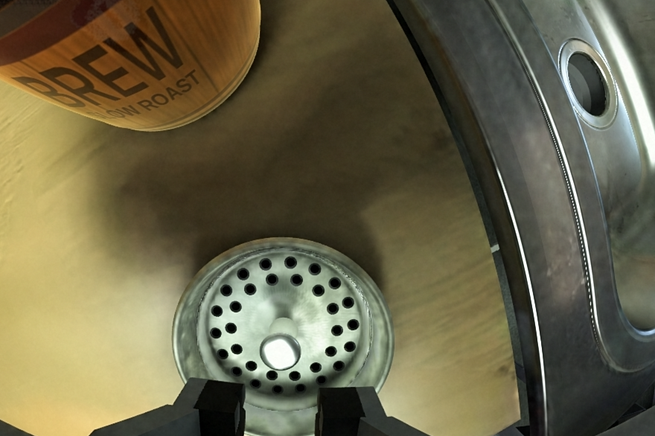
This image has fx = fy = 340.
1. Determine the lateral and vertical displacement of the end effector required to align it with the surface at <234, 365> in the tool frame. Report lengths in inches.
Go 0.9 inches left and 0.6 inches down.
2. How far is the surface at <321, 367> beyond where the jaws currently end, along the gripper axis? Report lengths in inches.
Approx. 2.0 inches.
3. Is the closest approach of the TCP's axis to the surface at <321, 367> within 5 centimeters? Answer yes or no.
Yes.
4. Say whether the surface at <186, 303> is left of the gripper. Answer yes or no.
Yes.
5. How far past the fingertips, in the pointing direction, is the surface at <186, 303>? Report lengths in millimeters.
29 millimeters ahead.
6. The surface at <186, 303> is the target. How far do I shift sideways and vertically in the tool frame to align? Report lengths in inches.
Shift 1.4 inches left and 0.8 inches up.
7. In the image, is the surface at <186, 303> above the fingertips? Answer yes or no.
Yes.
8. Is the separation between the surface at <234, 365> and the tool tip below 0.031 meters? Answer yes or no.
No.
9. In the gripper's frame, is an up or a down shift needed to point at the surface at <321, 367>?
It's down.
